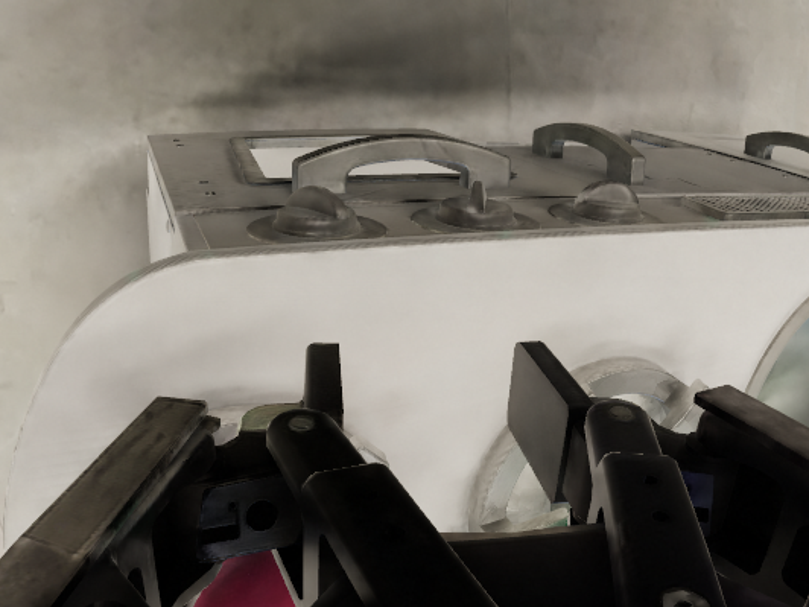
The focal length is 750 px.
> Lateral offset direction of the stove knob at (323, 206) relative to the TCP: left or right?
Left.
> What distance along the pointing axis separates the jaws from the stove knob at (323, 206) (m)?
0.147 m.
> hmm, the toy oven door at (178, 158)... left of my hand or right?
Left.
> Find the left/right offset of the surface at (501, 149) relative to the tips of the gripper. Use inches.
5.0 in right.
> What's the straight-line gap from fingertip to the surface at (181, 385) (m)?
0.126 m.
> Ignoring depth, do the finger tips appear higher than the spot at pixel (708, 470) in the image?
Yes.
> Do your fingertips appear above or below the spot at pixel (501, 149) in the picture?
Below.
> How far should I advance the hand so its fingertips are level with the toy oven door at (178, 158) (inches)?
13.2 in.
